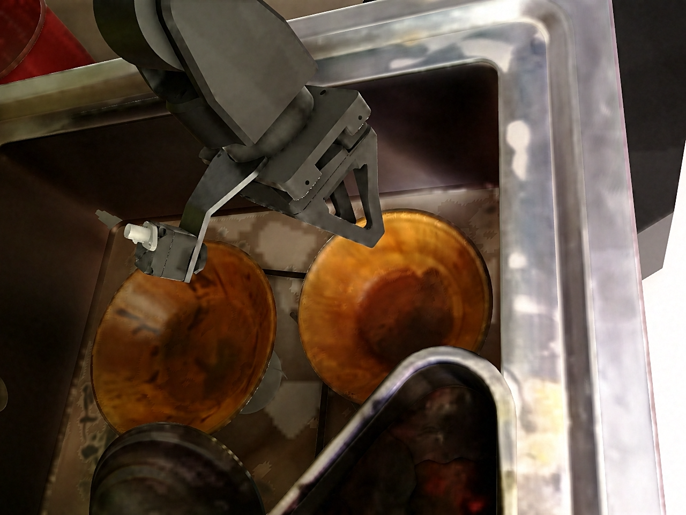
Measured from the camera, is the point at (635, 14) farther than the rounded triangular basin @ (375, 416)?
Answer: Yes
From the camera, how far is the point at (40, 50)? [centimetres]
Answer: 155.1cm
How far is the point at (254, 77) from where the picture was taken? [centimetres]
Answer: 30.0cm
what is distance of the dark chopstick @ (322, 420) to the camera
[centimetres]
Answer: 57.8cm
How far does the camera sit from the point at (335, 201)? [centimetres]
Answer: 41.7cm
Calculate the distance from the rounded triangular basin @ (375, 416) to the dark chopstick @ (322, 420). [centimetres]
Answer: 20.7cm
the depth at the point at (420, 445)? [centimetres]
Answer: 37.7cm
